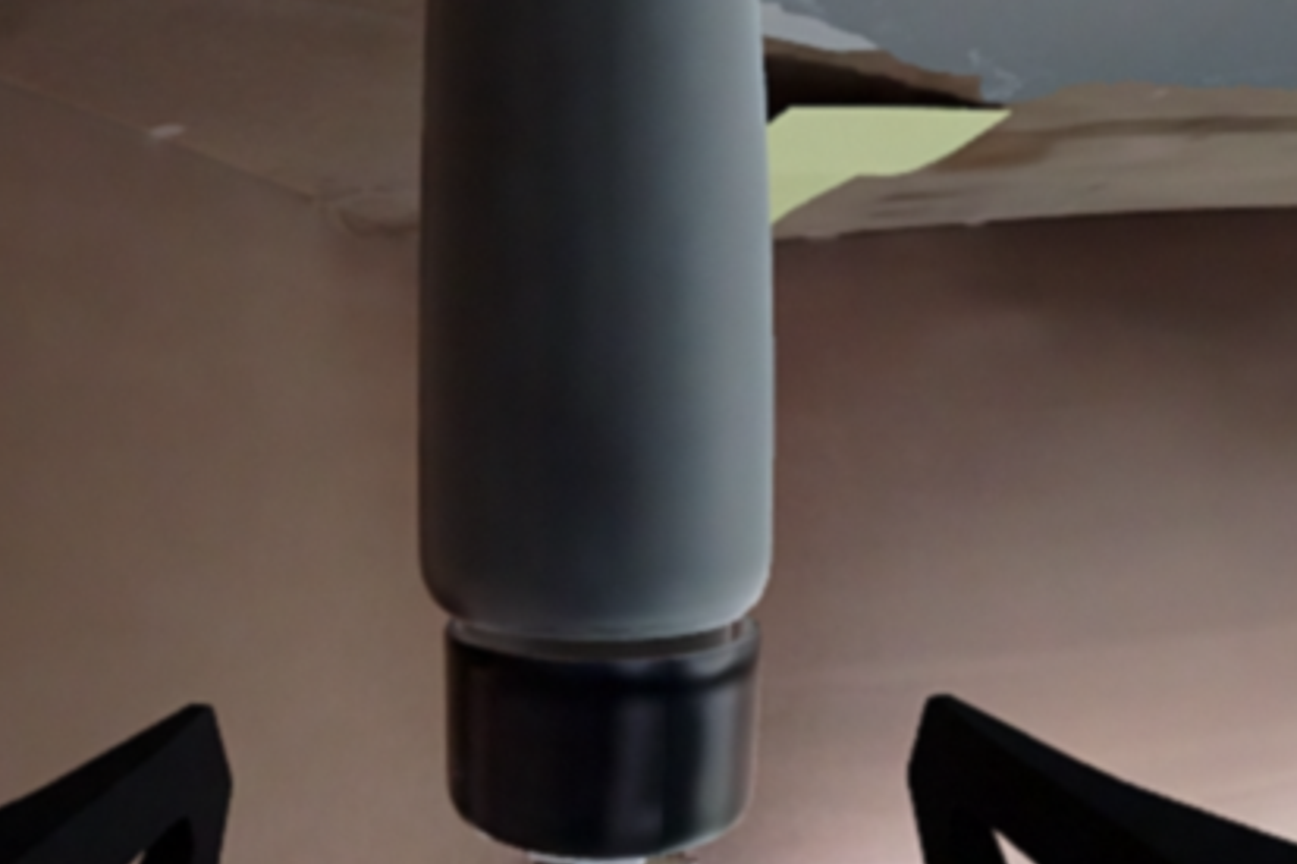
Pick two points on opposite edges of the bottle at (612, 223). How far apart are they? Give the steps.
Physical size ≈ 6.0 cm
Endpoints: (418, 223), (769, 223)
Apparent size = 769 − 418 = 351 px
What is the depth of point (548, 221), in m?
0.140
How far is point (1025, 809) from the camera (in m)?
0.080
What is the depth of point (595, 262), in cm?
13.8
